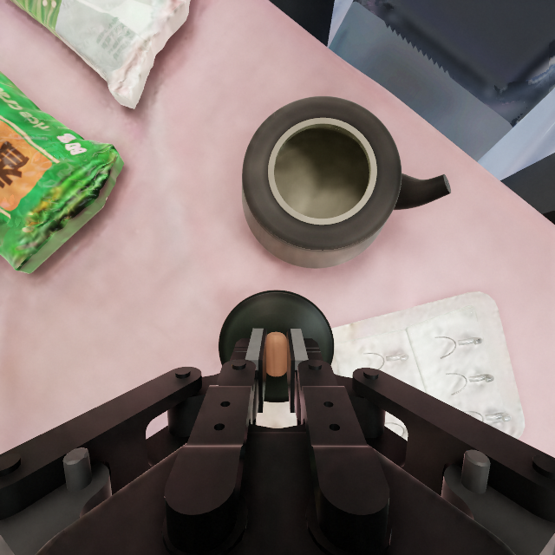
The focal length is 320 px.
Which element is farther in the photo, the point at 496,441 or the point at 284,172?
the point at 284,172

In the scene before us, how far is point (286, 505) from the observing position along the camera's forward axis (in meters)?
0.061

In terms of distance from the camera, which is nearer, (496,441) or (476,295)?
(496,441)

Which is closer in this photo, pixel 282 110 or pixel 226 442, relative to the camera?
pixel 226 442

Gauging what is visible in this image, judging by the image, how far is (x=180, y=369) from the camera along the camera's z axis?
0.108m

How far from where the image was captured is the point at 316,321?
0.532 feet

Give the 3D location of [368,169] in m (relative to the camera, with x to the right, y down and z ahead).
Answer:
(0.062, -0.074, 0.221)

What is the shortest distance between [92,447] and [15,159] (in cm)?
20.7

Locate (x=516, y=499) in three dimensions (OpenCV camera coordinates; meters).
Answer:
(0.051, 0.047, 0.068)

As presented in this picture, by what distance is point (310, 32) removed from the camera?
48.3 cm

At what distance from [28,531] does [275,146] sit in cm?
17.0

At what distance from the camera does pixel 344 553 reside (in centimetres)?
5.2

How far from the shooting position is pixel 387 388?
100 millimetres

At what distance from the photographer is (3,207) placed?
0.205 metres

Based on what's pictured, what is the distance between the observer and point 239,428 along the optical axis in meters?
0.073

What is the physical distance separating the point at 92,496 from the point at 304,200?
0.194m

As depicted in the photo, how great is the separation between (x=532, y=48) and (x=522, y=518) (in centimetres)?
41.3

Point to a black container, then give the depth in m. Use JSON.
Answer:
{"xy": [325, 167], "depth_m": 0.224}
